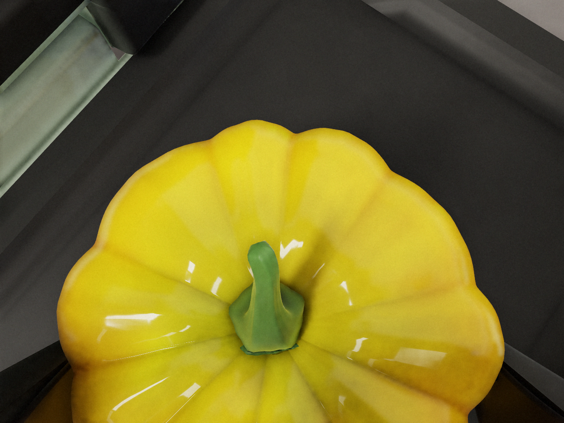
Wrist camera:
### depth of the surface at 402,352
That's 8.7 cm.

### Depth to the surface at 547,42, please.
Looks like 18.1 cm.

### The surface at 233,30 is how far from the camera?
It's 18.7 cm away.

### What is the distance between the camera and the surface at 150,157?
The surface at 150,157 sits about 17.8 cm away.

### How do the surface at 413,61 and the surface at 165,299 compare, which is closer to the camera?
The surface at 165,299 is the nearer one.

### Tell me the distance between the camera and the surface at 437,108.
It's 18.4 cm away.

